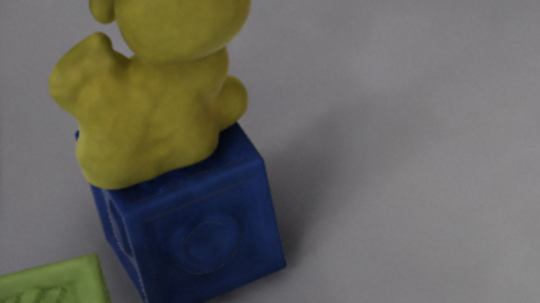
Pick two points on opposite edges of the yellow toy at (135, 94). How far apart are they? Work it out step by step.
Real size ≈ 7.2 cm
Opposite edges: (50, 94), (248, 94)
Size in the image = 248 - 50 = 198 px
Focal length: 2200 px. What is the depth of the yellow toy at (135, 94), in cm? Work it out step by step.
Depth = focal length × real size / size in the image = 2200 × 7.2 / 198 = 80.0 cm
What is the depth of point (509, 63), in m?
0.882
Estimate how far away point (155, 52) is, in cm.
74.2
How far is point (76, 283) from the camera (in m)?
0.738
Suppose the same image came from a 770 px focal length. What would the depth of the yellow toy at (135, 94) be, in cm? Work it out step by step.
Depth = focal length × real size / size in the image = 770 × 7.2 / 198 = 28.0 cm
